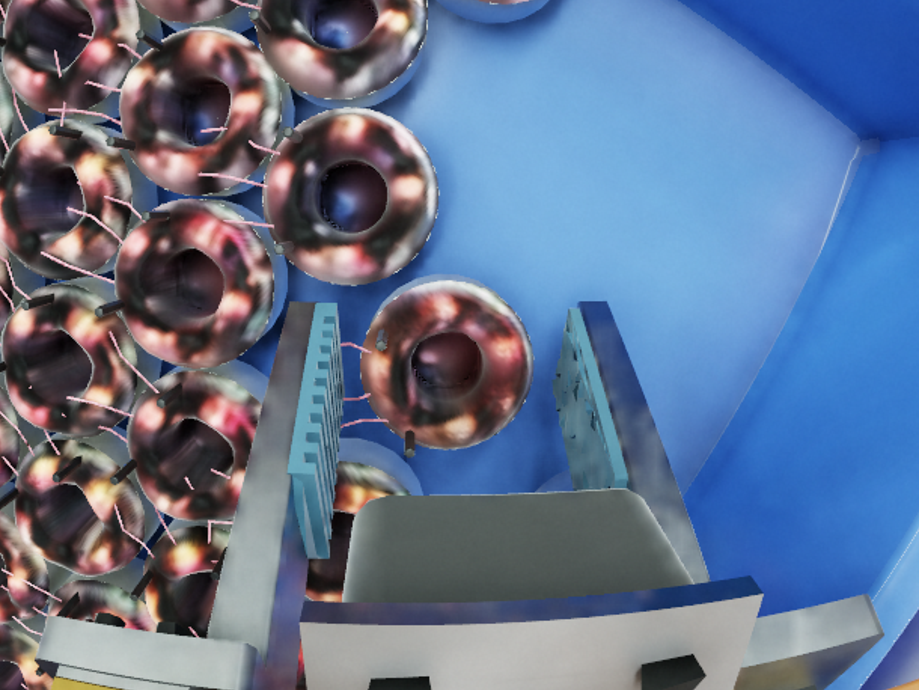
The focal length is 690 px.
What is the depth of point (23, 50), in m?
0.130
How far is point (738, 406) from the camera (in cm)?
15.8
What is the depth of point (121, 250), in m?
0.130
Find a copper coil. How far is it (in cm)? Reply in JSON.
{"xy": [449, 380], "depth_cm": 15.4}
